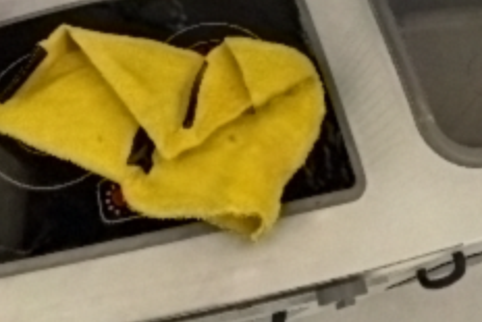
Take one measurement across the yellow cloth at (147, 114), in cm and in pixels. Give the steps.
Physical span ≈ 10.9 cm
Opposite edges: (126, 203), (165, 43)
Apparent span = √((165 − 126)² + (203 − 43)²) = 165 px
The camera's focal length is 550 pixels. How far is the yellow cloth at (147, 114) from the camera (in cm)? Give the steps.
Depth = focal length × physical span / apparent span = 550 × 10.9 / 165 = 36.3 cm
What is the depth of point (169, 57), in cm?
35.0
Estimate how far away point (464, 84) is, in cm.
43.8
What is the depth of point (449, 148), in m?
0.353
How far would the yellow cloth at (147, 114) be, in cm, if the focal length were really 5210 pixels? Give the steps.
Depth = focal length × physical span / apparent span = 5210 × 10.9 / 165 = 344.2 cm
